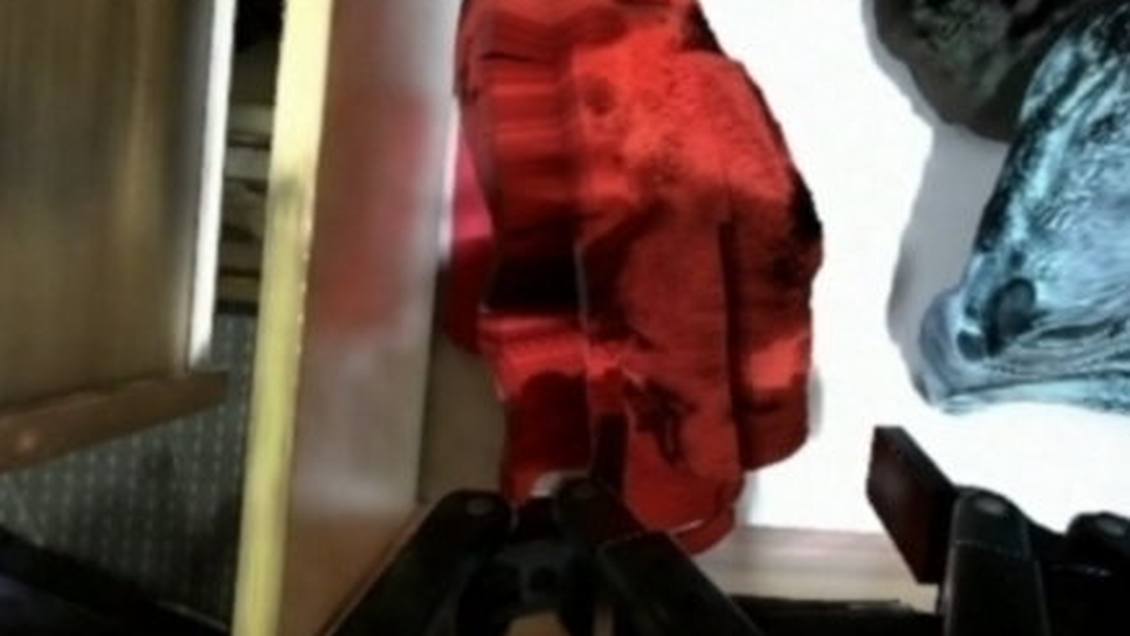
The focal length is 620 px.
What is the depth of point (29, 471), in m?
0.81
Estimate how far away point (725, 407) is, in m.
0.23
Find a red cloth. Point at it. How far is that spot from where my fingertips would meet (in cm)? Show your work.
Where the fingertips would meet: at (745, 438), depth: about 17.0 cm
Red cloth: at (678, 308), depth: about 22.0 cm
Ahead = object depth - fingertip depth = 22.0 - 17.0 = 5.0 cm
Right of the fingertips: about -1.6 cm
Down from the fingertips: about -3.6 cm
Total distance = sqrt(ahead^2 + right^2 + down^2) = sqrt(5.0^2 + (-1.6)^2 + (-3.6)^2) = 6.4 cm
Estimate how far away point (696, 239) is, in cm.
22.5
